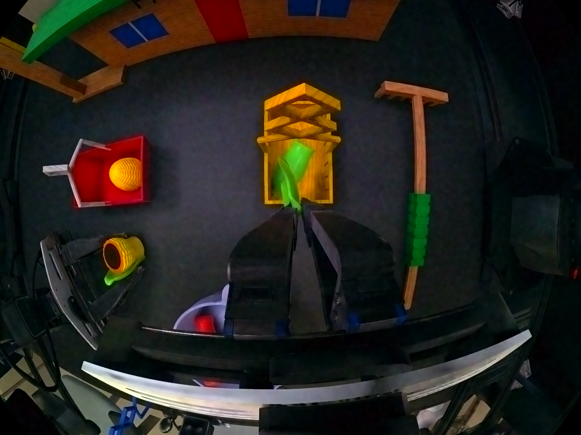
Q1. Estimate the camera's range to the rake at <417, 233>. (in millimeters) Write numbers in words.
A1. Two hundred eight millimetres

Q2. How far do you reckon point <375, 164> is from the holder at <130, 424>? (in millimeters) Write numbers in words.
A2. Four hundred twelve millimetres

Q3. What's the range from the camera to the holder at <130, 424>? (in millimeters) Write numbers in words.
A3. One hundred fifty-one millimetres

